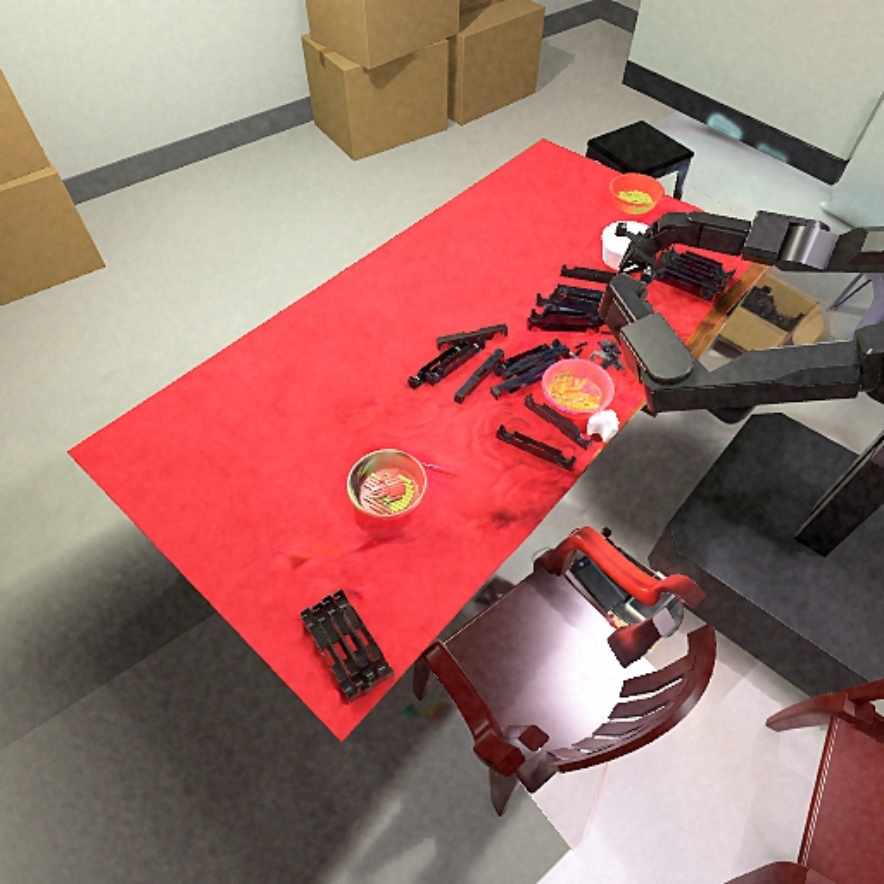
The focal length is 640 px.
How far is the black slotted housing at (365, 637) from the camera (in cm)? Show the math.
Actual size ≈ 20.3 cm
Edge pixels: (336, 591), (391, 678)
Size in pixels = sqrt((391 - 336)^2 + (678 - 591)^2) = 103 px
Distance from the camera = focal length * actual size / size in pixels = 640 * 20.3 / 103 = 126.1 cm
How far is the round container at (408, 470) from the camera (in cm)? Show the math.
Actual size ≈ 16.0 cm
Edge pixels: (361, 457), (412, 509)
Size in pixels = sqrt((412 - 361)^2 + (509 - 457)^2) = 73 px
Distance from the camera = focal length * actual size / size in pixels = 640 * 16.0 / 73 = 140.3 cm
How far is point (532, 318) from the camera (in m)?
1.700
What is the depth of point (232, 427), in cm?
152.5
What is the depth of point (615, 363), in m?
1.649
